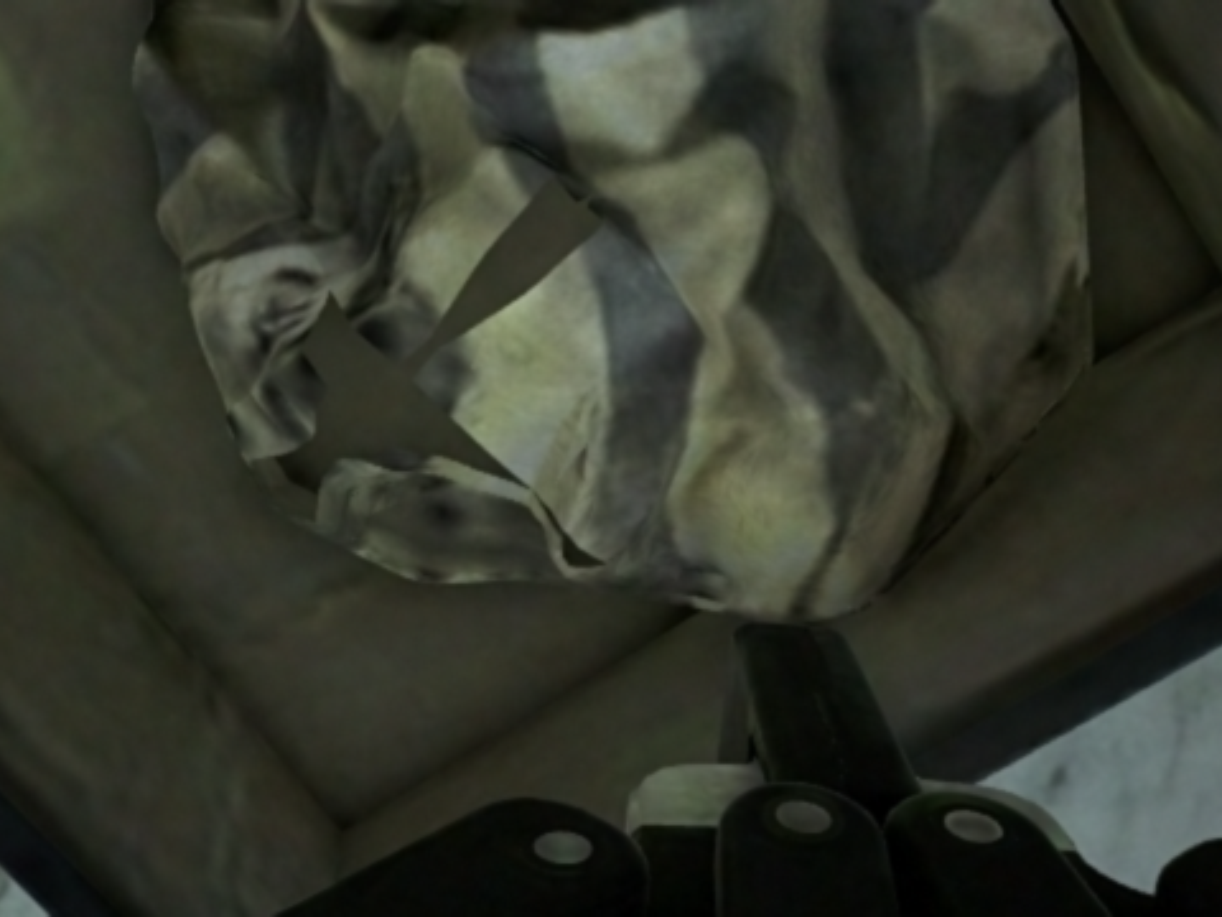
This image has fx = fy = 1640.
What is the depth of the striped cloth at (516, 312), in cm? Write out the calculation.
Actual size ~ 20.0 cm
Opposite edges: (190, 312), (1091, 312)
Size in the image = 1091 - 190 = 901 px
Depth = focal length * actual size / size in the image = 1640 * 20.0 / 901 = 36.4 cm
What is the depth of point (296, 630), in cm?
42.3
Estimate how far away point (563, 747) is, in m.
0.402
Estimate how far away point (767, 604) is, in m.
0.374
